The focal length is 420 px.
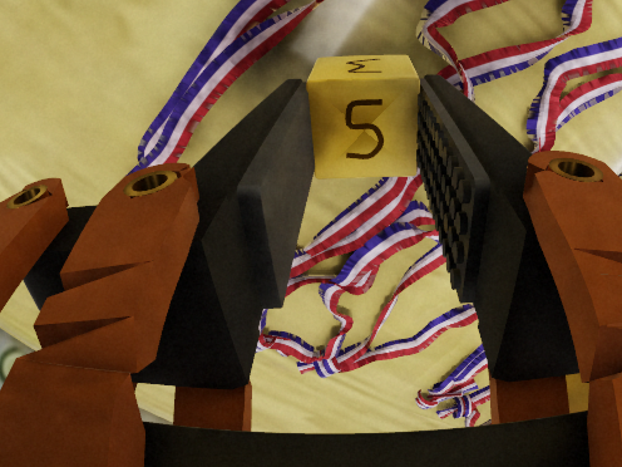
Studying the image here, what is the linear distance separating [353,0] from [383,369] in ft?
0.564

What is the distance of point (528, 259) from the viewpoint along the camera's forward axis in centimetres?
3.7

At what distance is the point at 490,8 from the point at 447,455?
0.411 feet

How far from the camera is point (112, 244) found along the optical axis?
32mm

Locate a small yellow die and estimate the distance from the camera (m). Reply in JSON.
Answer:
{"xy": [374, 108], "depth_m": 0.094}

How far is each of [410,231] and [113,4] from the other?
0.129 meters

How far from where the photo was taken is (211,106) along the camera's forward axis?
130mm

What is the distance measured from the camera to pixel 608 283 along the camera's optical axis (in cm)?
2.2

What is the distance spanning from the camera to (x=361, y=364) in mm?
194

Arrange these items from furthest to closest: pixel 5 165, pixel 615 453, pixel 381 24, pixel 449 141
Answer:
pixel 5 165
pixel 381 24
pixel 449 141
pixel 615 453

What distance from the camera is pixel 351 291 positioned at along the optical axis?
6.51 inches

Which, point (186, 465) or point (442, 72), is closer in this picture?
point (186, 465)

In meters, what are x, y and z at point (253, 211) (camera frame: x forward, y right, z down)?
(0.053, -0.007, -0.003)

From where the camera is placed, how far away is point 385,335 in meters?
0.192

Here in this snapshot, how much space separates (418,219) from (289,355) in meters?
0.104

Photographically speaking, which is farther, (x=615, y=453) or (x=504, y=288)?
(x=504, y=288)

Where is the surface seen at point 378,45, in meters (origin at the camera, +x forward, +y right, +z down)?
(0.118, 0.019, -0.057)

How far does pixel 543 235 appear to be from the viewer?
0.032 metres
